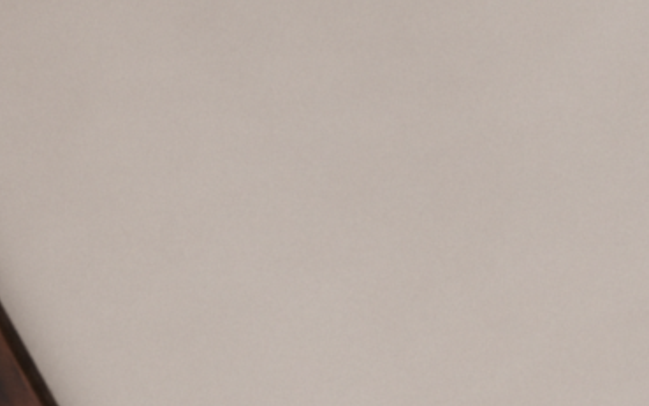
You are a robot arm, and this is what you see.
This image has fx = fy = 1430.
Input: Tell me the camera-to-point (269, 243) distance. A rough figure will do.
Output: roughly 37 centimeters
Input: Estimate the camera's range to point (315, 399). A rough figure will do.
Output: roughly 37 centimeters
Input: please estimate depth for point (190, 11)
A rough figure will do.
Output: roughly 36 centimeters
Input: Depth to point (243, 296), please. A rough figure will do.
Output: roughly 37 centimeters
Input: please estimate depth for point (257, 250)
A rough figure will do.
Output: roughly 37 centimeters
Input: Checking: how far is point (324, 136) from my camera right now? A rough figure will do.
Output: roughly 37 centimeters
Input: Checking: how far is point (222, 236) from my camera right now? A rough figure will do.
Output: roughly 37 centimeters
